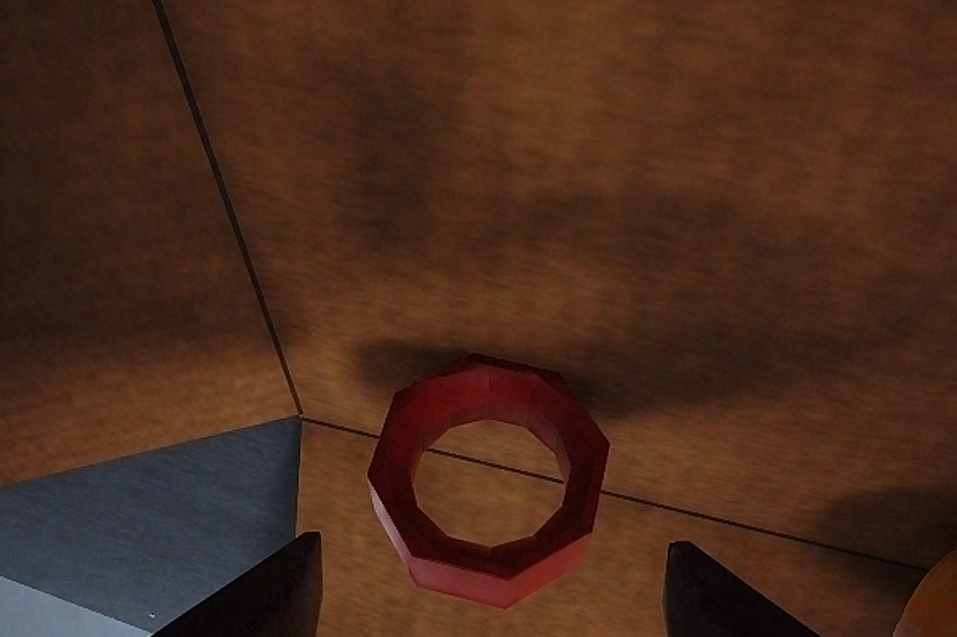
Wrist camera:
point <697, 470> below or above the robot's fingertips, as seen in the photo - above
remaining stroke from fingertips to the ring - 20 mm
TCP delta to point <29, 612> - left by 219 mm; down by 197 mm; forward by 279 mm
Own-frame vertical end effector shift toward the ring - up
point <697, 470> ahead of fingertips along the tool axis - 31 mm
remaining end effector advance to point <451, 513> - 53 mm
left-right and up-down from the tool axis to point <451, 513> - left by 8 mm; down by 21 mm
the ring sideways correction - right by 2 mm
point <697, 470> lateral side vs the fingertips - right
